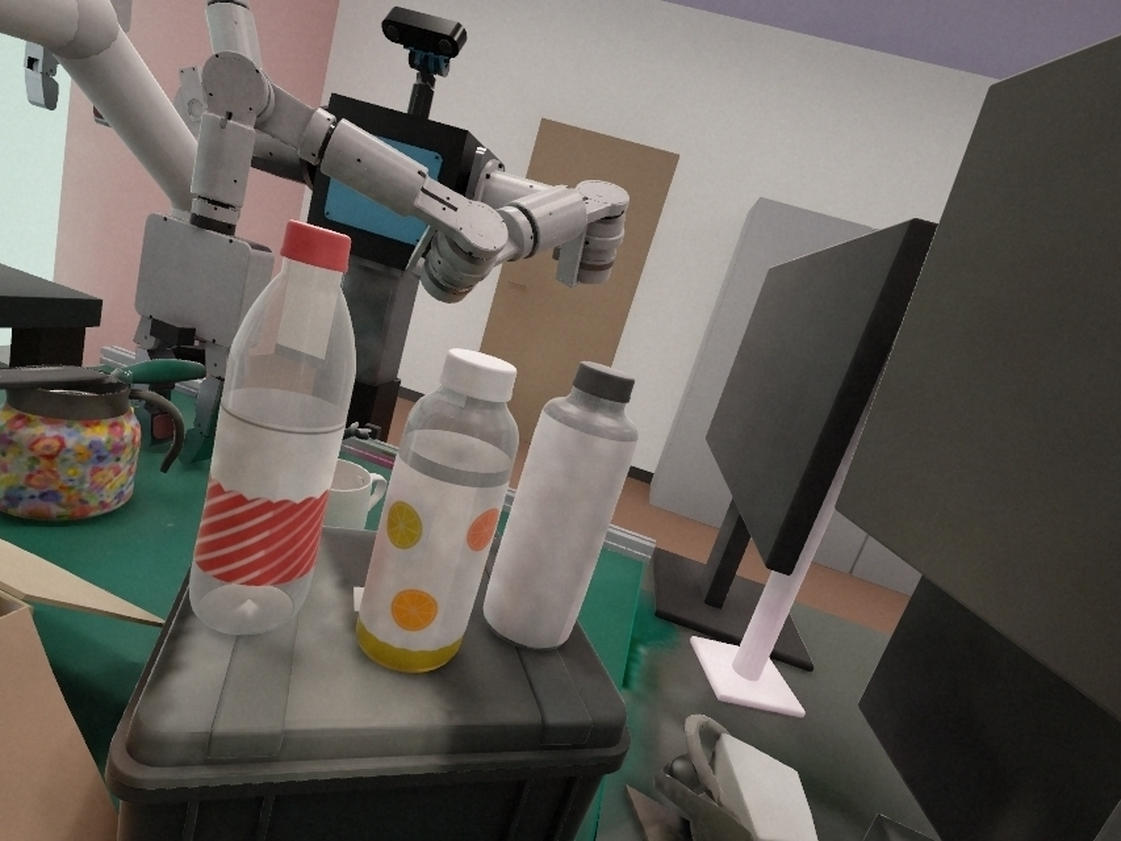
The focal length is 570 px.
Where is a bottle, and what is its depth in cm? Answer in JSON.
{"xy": [465, 496], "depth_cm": 29.8}
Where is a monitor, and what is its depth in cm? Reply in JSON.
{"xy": [810, 396], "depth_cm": 53.7}
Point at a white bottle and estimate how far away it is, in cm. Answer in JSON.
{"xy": [522, 593], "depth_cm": 36.5}
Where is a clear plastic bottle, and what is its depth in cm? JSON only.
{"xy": [275, 457], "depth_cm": 28.5}
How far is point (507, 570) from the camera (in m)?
0.371
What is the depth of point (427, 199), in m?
0.774
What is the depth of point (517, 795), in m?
0.329
